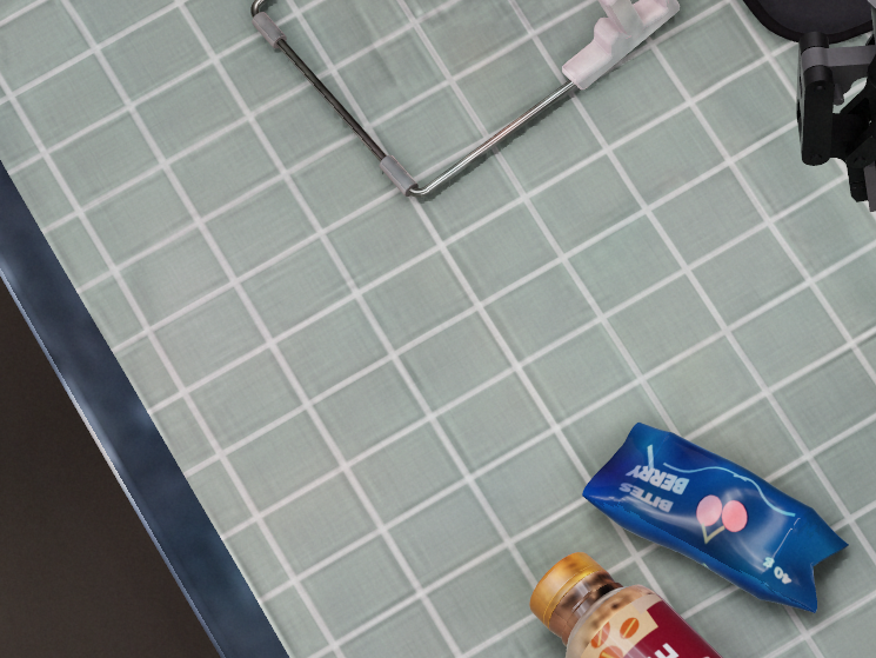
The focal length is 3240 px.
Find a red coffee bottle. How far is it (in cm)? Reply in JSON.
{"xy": [636, 655], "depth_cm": 146.0}
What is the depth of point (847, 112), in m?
1.360
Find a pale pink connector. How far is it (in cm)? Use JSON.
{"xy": [614, 38], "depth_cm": 159.4}
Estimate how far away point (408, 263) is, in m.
1.592
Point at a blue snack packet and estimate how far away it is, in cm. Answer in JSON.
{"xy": [733, 522], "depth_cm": 150.3}
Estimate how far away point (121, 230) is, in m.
1.614
